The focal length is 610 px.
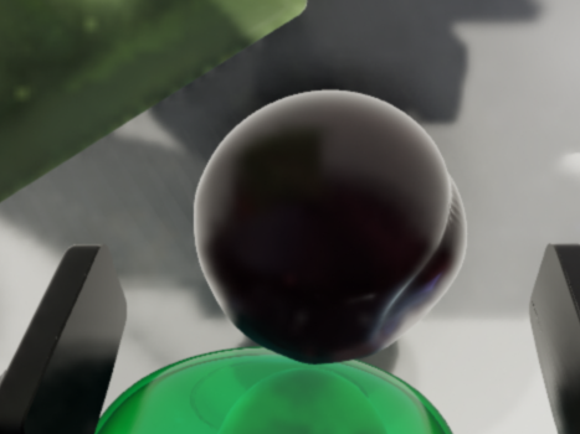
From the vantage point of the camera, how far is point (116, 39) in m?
0.067

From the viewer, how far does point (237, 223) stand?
0.101 m

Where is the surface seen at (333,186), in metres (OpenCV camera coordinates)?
(0.007, -0.005, 0.095)

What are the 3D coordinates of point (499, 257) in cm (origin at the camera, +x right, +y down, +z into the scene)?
(5.9, 1.1, 16.7)

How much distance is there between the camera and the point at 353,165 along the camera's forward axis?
0.097m

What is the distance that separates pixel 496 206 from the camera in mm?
153

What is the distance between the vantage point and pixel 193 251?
17.2 cm

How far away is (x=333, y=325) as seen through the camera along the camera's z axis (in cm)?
10.1

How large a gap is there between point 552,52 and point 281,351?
3.18 inches

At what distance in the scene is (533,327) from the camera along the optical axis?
0.397 ft

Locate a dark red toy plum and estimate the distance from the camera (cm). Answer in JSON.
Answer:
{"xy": [332, 234], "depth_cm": 9.5}

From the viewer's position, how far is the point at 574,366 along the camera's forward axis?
0.098m

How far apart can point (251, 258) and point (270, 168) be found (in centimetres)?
1.5
